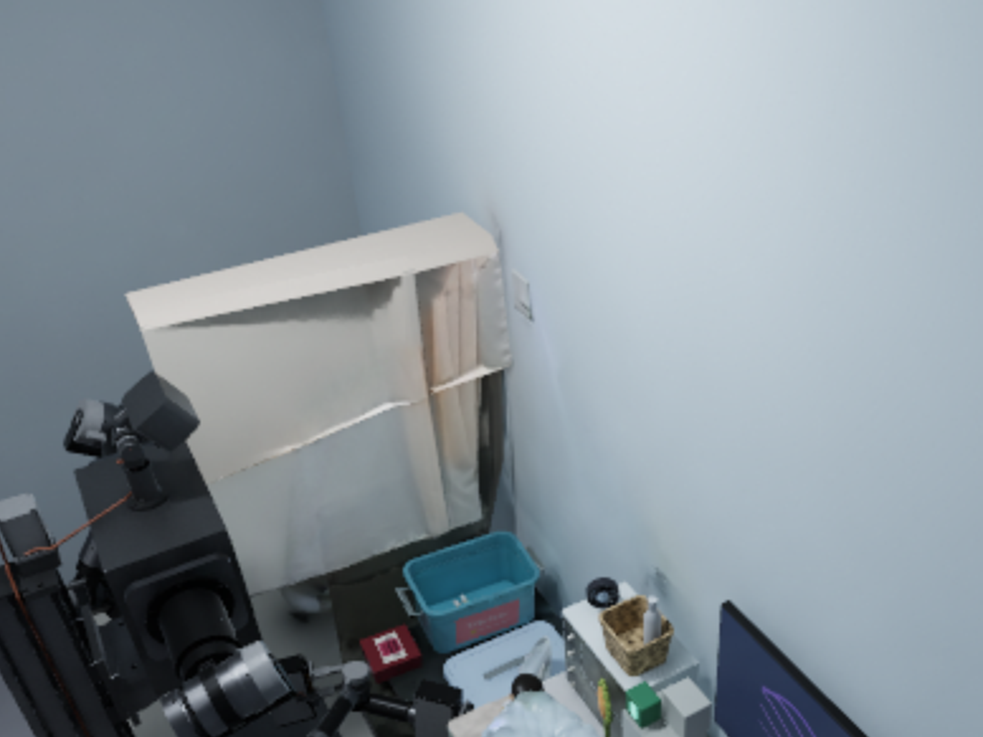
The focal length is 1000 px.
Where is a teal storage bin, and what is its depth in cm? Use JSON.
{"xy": [482, 573], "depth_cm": 237.4}
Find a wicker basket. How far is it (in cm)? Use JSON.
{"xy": [614, 619], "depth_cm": 172.9}
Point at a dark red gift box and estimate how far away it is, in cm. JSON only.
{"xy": [383, 657], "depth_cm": 217.0}
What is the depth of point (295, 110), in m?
2.831
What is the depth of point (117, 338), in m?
2.875
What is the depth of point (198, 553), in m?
1.558
